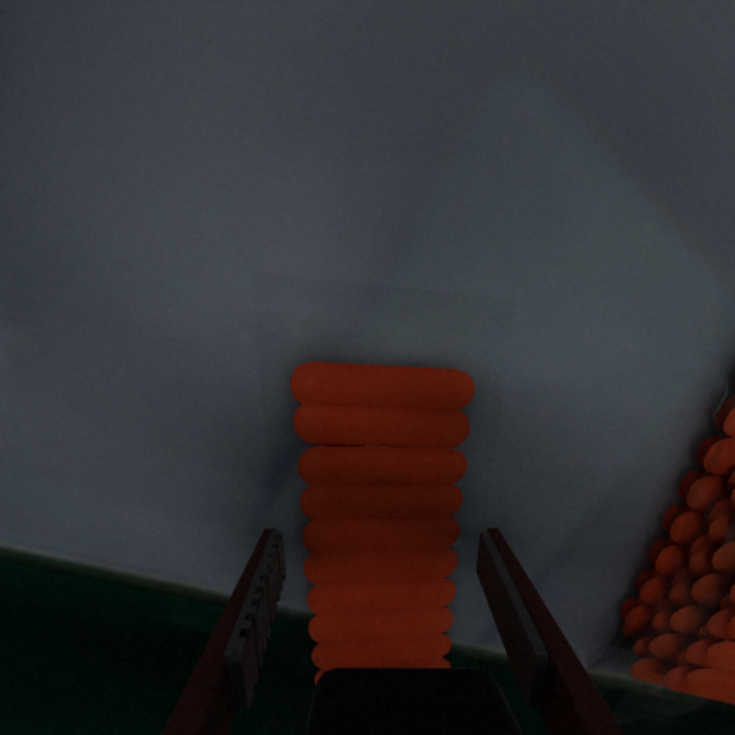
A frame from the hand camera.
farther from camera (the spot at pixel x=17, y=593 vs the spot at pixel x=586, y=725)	The spot at pixel x=17, y=593.
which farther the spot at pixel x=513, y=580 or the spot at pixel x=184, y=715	The spot at pixel x=513, y=580.
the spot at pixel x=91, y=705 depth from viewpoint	16cm.
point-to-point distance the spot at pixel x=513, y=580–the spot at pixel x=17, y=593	20cm.
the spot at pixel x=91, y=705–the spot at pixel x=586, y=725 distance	22cm.
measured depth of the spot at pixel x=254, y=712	16cm.
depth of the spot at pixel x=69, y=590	14cm.
